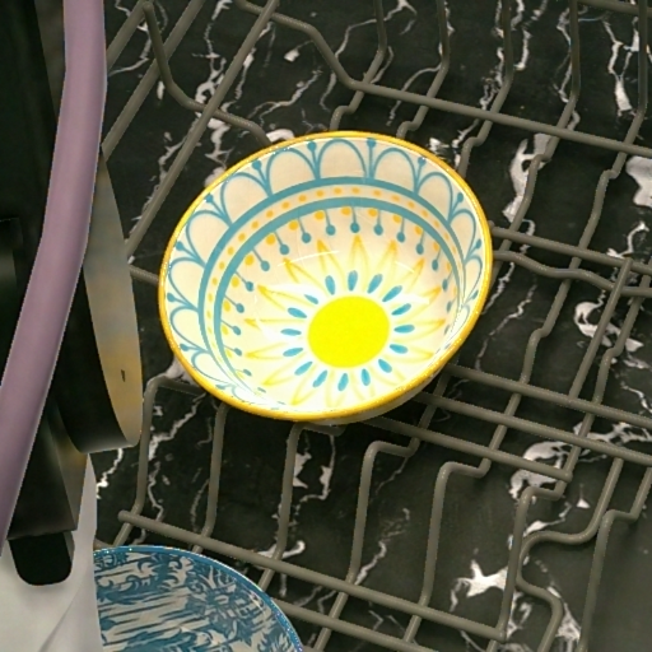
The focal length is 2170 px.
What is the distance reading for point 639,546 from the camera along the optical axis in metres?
0.786

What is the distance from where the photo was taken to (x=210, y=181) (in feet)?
3.008

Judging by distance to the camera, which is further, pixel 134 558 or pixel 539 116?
pixel 539 116

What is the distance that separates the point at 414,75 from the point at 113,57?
164 millimetres

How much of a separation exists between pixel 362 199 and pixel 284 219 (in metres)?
0.031

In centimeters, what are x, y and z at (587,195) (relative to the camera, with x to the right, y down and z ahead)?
(10.7, -5.4, 88.9)

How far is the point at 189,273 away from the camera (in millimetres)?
811

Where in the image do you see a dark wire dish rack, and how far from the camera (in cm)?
(544, 395), 81.6 cm

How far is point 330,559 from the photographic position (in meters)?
0.797

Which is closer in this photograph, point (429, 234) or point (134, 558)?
point (134, 558)

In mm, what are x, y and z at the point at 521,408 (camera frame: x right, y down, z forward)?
(75, 31, 828)

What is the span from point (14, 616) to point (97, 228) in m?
0.078

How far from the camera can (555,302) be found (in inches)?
33.30

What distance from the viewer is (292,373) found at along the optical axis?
0.821 metres

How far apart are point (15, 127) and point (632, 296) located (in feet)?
1.581

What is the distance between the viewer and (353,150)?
2.689 feet

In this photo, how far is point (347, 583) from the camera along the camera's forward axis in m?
0.779

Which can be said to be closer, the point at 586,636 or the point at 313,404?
the point at 586,636
